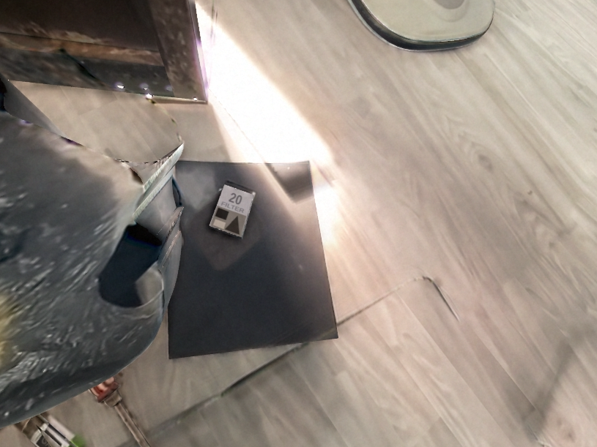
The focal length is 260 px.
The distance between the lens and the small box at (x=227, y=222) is 374 mm.
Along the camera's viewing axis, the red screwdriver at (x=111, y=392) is 286 mm out.
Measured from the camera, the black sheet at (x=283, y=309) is 370 mm away.
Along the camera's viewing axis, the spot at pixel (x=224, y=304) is 355 mm out.
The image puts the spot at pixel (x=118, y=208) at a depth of 217 mm.
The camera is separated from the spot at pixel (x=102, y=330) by 225 mm.
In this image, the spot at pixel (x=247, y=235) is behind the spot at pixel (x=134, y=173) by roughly 158 mm.
